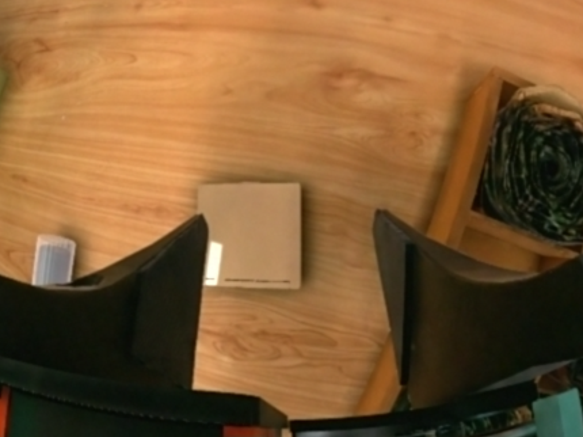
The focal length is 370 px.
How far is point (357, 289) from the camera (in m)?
0.230
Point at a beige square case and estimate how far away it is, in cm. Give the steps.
Position in the image: (256, 246)
Edge pixels: (248, 181), (248, 287)
Apparent size = 287 - 181 = 106 px
Physical size ≈ 6.6 cm
Depth = focal length × physical size / apparent size = 370 × 6.6 / 106 = 23.0 cm
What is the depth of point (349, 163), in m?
0.239
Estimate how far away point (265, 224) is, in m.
0.227
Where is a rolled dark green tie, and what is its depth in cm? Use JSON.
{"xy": [551, 130], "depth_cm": 17.5}
